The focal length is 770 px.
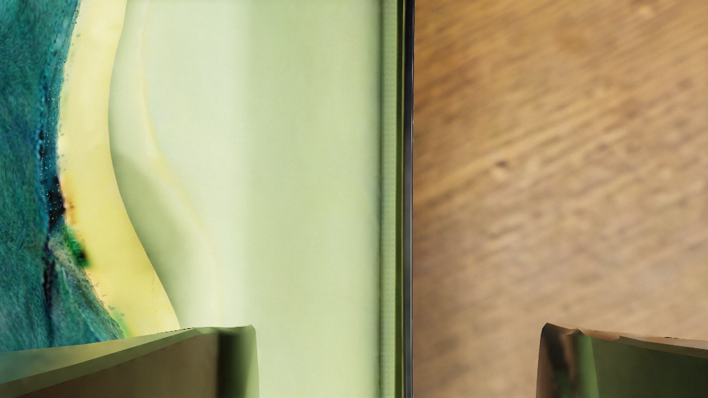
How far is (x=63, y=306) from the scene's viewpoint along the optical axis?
0.16m

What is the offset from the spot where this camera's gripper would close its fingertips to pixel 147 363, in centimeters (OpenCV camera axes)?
(-2.0, -1.2, -4.9)

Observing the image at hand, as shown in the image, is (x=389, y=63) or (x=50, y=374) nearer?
(x=50, y=374)

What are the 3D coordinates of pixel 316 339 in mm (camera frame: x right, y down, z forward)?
(-9, 32, 176)

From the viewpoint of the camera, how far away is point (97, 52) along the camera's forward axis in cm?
16.9

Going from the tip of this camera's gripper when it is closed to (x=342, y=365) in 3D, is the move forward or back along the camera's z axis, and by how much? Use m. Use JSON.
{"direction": "forward", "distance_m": 0.073}

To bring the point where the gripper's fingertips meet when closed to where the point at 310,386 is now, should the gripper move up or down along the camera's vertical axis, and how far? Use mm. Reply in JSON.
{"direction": "down", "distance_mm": 19}

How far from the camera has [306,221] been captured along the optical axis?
17.4 cm

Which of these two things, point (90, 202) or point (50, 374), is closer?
point (50, 374)

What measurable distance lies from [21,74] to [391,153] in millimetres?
76

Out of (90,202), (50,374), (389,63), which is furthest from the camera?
(90,202)

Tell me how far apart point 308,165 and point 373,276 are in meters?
0.03

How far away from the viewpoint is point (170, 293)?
0.590 feet

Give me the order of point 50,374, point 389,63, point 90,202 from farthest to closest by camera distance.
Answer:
point 90,202, point 389,63, point 50,374

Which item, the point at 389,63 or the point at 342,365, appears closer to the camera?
the point at 389,63

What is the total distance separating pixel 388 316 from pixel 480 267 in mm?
36

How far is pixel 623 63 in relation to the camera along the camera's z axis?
0.563 feet

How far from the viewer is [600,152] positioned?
0.17 m

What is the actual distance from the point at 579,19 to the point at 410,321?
82 mm

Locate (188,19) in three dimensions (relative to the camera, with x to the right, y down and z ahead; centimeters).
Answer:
(-3.7, -4.1, 17.4)

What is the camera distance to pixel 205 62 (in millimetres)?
174

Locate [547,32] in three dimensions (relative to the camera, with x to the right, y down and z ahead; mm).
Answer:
(44, -37, 173)

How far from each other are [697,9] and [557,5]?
30 mm

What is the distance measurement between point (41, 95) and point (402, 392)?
0.09m

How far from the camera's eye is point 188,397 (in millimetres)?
65

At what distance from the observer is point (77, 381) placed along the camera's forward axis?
4.0 centimetres

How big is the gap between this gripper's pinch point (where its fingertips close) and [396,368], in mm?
38
